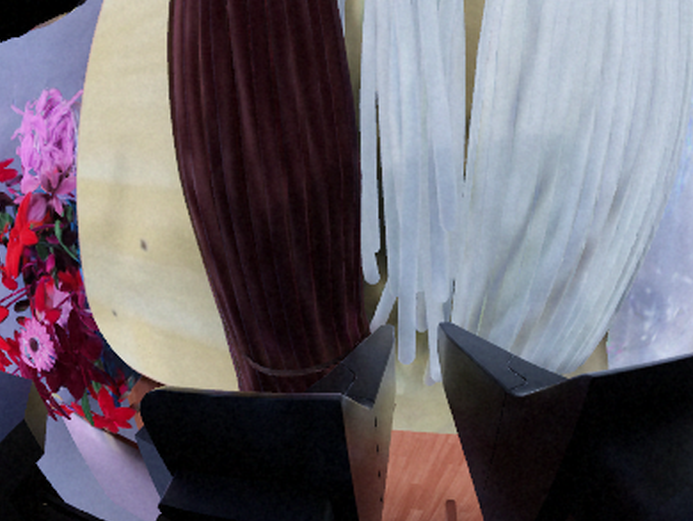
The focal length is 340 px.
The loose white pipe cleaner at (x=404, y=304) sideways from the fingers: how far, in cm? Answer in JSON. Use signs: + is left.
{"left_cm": 0.3}

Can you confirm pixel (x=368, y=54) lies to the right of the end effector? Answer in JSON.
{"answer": false}

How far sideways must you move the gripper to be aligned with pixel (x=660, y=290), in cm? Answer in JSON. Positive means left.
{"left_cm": -11.3}

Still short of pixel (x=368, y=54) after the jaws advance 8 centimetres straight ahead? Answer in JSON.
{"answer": false}

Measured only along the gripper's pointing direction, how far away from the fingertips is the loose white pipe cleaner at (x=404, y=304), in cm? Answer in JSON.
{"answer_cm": 0.7}

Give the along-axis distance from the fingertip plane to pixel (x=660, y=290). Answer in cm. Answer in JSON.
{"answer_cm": 1.2}

